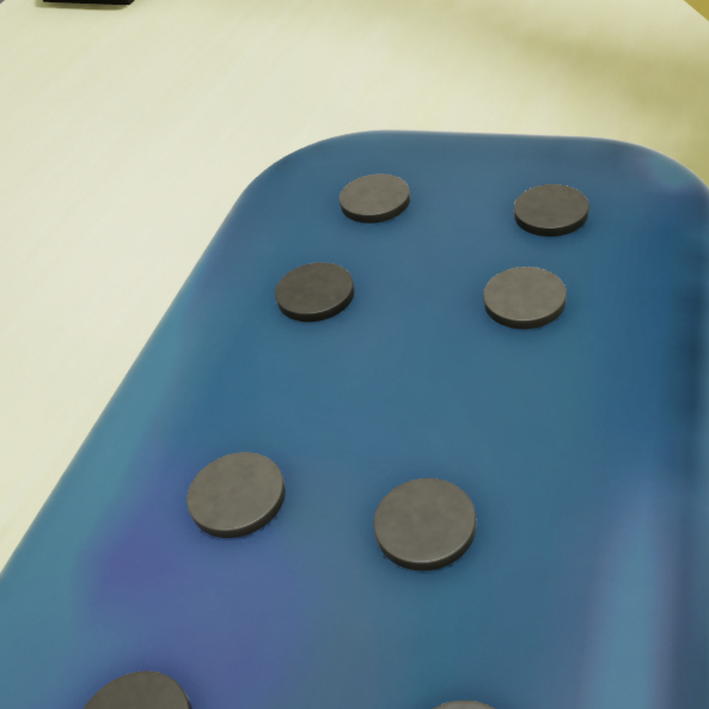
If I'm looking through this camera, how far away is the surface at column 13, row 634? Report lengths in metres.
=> 0.167 m
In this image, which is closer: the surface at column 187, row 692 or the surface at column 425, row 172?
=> The surface at column 187, row 692
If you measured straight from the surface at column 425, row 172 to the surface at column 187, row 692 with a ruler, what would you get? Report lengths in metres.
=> 0.155 m
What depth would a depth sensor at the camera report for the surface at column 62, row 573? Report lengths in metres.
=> 0.175 m
